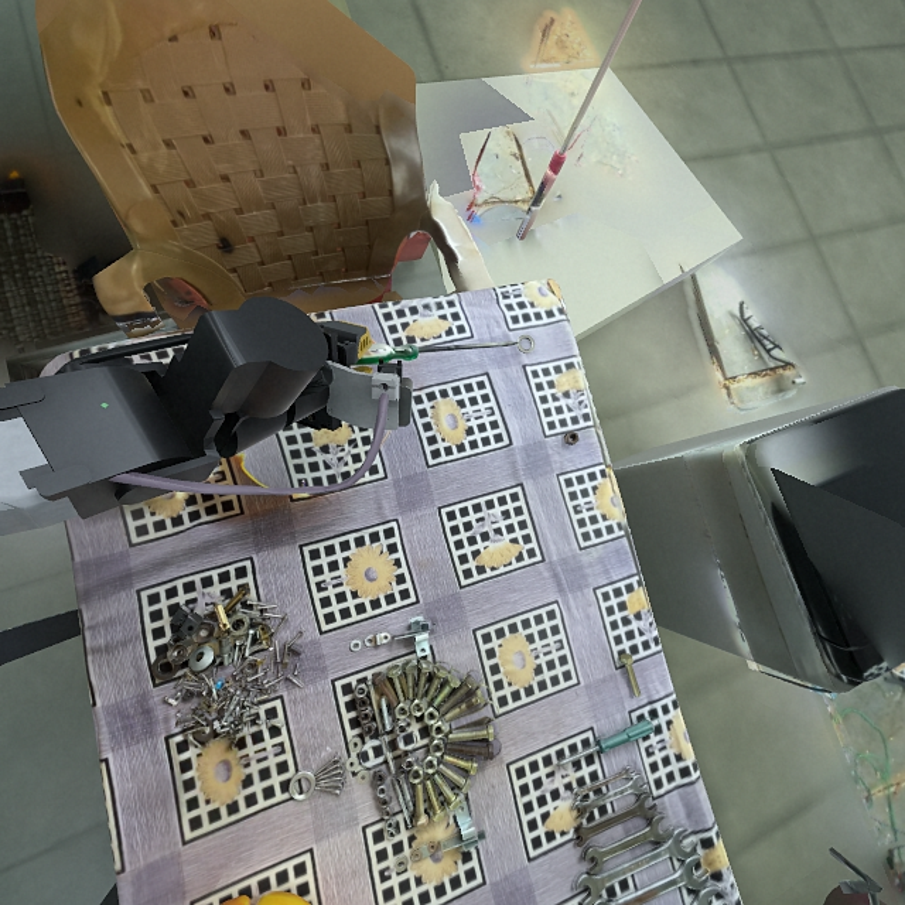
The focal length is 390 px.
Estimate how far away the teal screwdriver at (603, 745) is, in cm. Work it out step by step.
True size: about 14.7 cm
Edges: (557, 765), (653, 724)
Size in pixels = sqrt((653 - 557)^2 + (765 - 724)^2) = 104 px
Distance = focal length * true size / size in pixels = 390 * 14.7 / 104 = 55.1 cm
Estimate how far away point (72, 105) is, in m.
0.434
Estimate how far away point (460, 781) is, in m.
0.493
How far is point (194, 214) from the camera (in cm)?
55.0
